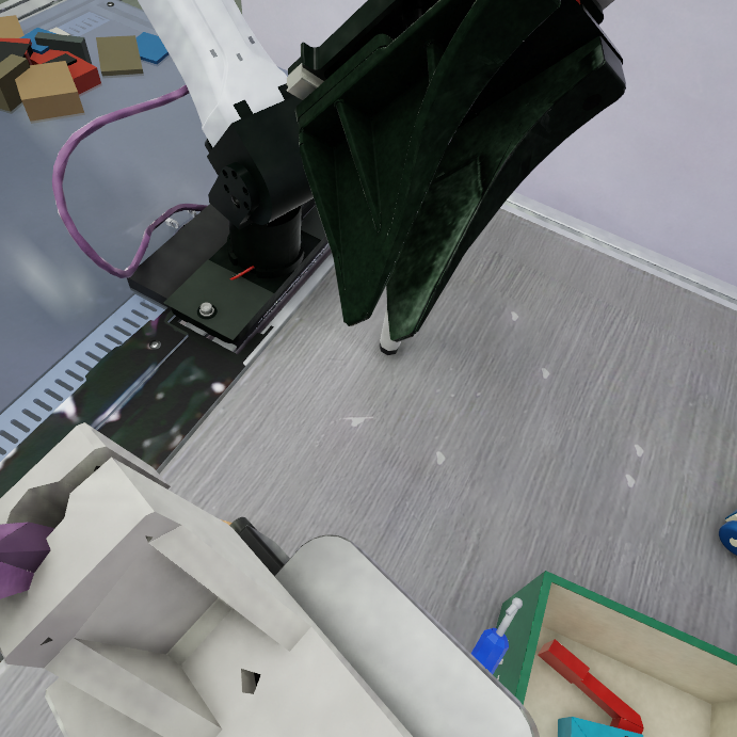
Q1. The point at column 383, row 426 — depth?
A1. Approximately 47 cm

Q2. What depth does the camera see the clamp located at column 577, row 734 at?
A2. Approximately 34 cm

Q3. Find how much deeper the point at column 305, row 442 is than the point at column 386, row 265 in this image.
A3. Approximately 26 cm

